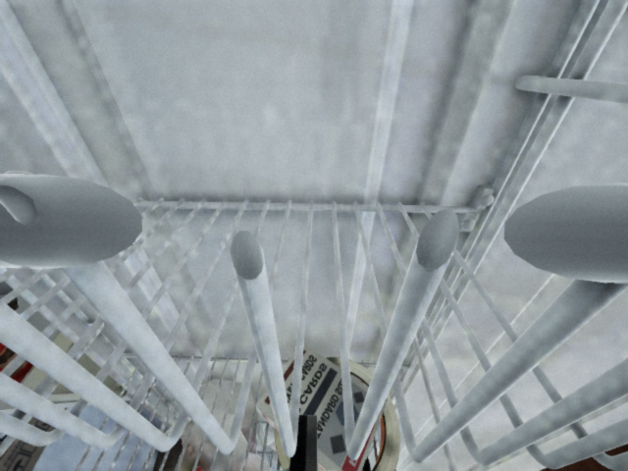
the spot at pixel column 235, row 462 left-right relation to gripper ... Left.
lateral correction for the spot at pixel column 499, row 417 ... 11.1 inches right.
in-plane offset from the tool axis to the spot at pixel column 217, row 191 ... 2.2 inches left, 5.1 inches up.
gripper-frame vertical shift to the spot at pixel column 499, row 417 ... 6.7 inches down.
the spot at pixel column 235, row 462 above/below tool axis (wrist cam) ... 5.3 inches down.
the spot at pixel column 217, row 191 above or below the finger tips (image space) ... Above.
